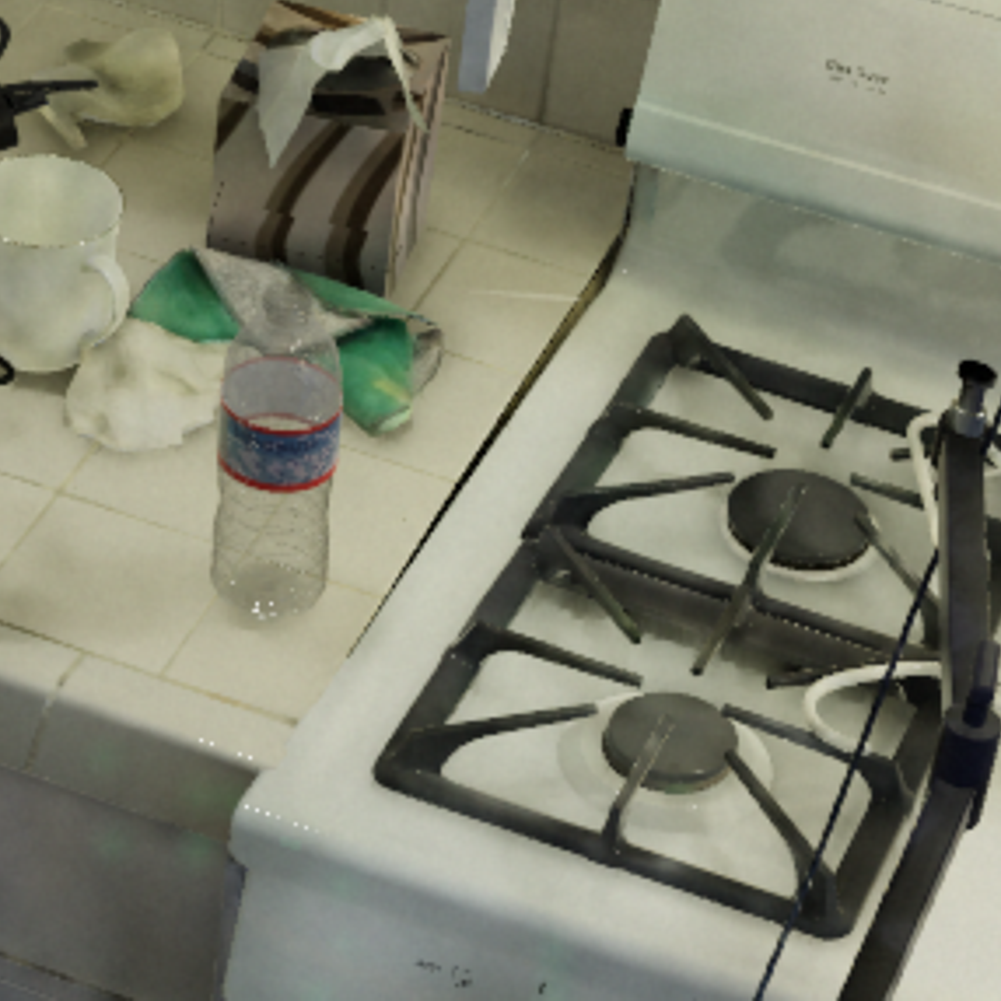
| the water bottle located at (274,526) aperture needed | 0.06 metres |
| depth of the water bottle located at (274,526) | 2.16 metres |
